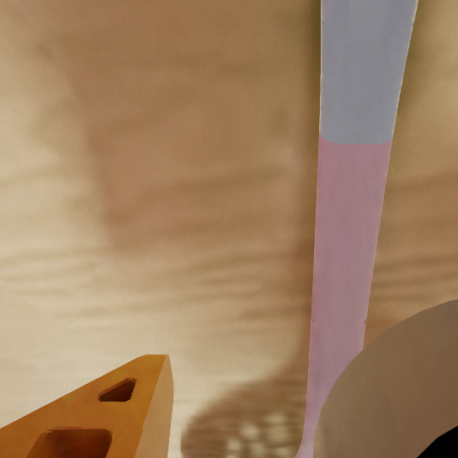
Input: What distance lies between the spot at pixel (325, 228) and the tips of the gripper?
1) 3.7 cm
2) 2.1 cm
3) 1.3 cm
Output: 1
Input: Hey, is the spot at pixel (331, 178) within 10 cm of your fingertips right now?
1) No
2) Yes
Output: 2
Input: How far should I advance the hand so its fingertips are level with the spot at pixel (327, 377)?
1) 2.6 cm
2) 0.8 cm
3) 1.5 cm
Output: 1
Input: Tell me if the tool tip is pointed at the spot at pixel (327, 377) with no more than 2.2 cm of miss.
1) Yes
2) No
Output: 2
